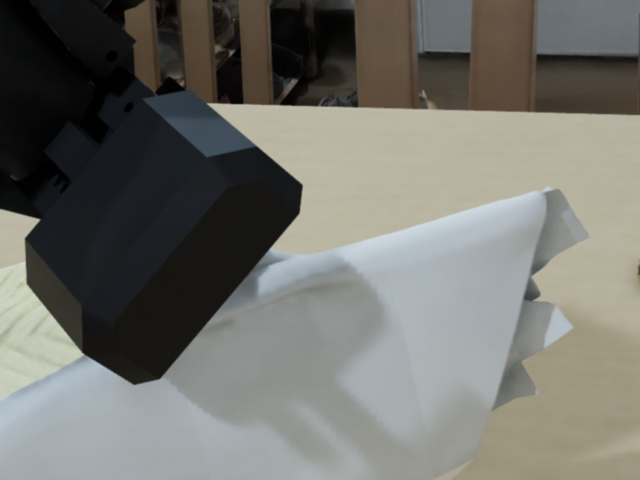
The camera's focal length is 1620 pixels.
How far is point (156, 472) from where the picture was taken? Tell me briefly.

It's roughly 46.8 cm from the lens.

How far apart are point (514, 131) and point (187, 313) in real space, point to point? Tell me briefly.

That's roughly 58.4 cm.

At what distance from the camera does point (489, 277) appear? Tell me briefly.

50.4 cm, roughly.

